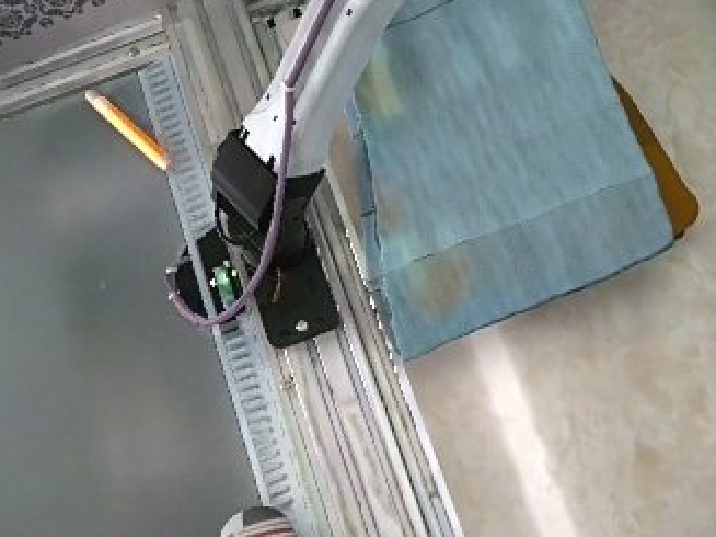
Does the spot at x=252, y=31 appear deeper in the image than the spot at x=651, y=154?
Yes.

how far is it the spot at x=651, y=154 to the blue folded cloth near x=478, y=169
15.0 centimetres.

What is the depth value of the blue folded cloth near x=478, y=169?
88.3 centimetres.

depth of the spot at x=454, y=332
86.9 centimetres.

